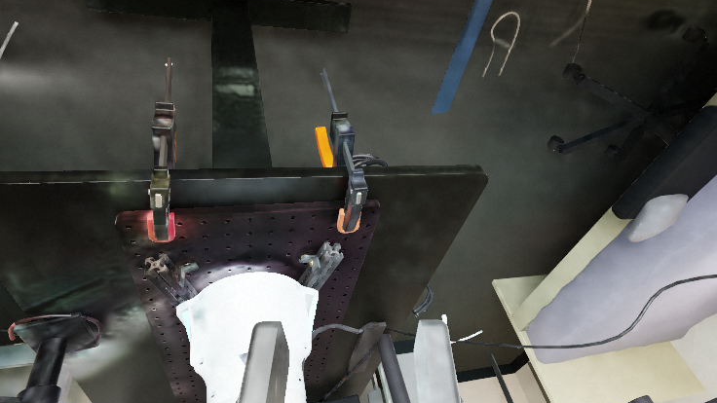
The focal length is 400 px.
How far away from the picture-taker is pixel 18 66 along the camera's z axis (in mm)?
1074

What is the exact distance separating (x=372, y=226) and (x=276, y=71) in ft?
2.831

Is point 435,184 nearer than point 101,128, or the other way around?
point 435,184

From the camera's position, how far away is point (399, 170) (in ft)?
1.661

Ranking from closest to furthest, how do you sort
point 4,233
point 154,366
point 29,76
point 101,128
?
point 4,233 → point 154,366 → point 29,76 → point 101,128

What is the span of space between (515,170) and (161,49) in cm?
148.2

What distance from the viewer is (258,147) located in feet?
1.979

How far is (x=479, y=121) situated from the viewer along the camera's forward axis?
5.151 ft

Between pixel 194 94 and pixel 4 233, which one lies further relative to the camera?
pixel 194 94

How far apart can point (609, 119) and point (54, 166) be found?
6.932 ft

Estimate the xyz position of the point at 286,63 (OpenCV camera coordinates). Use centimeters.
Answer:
(-21.8, -41.9, 122.8)

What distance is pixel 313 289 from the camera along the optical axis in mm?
570

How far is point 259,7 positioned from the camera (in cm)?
98.0

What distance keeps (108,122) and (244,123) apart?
855mm

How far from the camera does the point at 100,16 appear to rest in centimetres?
102.8

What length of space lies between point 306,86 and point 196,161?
0.480m

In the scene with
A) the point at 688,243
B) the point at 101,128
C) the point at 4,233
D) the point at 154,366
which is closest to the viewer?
the point at 4,233

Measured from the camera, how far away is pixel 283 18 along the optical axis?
1.012 m

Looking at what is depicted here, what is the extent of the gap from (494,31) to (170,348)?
1.256 m

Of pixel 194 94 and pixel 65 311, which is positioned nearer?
pixel 65 311

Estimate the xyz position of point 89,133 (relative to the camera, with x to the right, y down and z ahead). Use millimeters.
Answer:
(-839, -211, 1259)

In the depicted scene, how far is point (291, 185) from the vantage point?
0.467 meters

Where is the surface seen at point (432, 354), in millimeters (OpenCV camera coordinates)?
(18, 38, 101)
